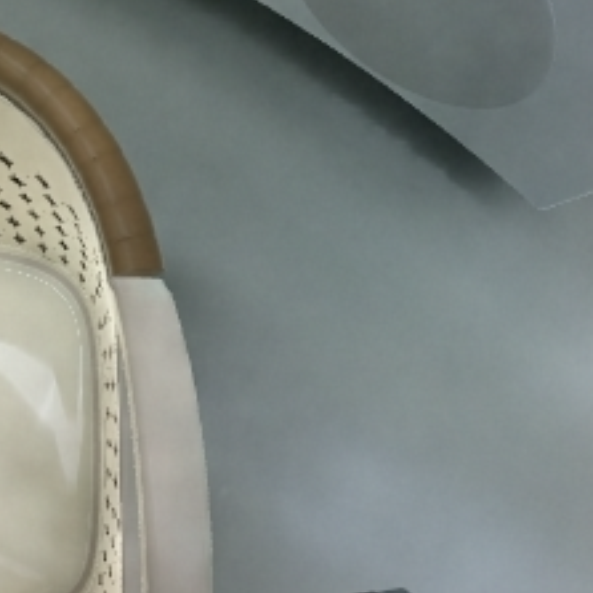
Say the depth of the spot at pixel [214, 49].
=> 26.0 cm
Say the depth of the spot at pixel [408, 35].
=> 20.0 cm
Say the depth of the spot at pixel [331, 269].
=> 26.3 cm
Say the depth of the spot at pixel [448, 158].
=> 28.6 cm
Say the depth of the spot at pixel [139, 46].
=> 25.1 cm
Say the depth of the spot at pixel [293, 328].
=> 25.6 cm
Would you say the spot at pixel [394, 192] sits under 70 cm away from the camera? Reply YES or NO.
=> YES
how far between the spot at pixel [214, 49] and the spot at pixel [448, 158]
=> 13.4 cm
